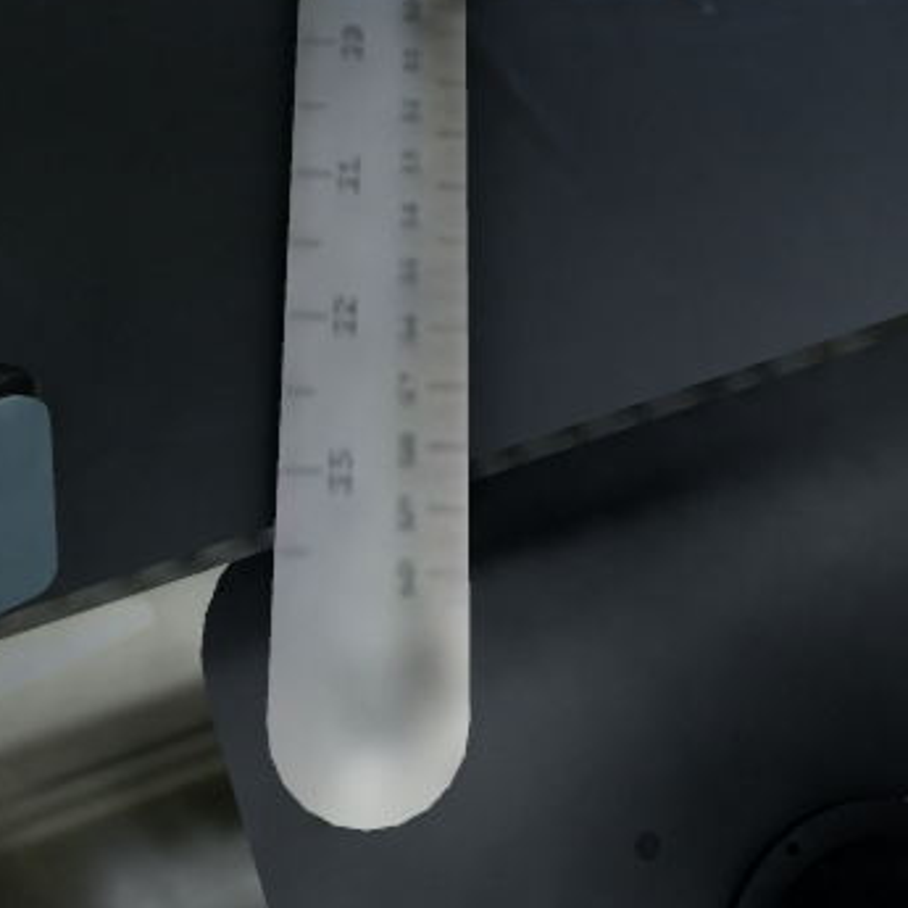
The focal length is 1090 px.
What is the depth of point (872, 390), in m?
0.639
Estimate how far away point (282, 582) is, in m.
0.164
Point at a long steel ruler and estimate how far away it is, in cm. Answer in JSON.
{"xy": [403, 738], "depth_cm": 15.9}
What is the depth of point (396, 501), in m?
0.169
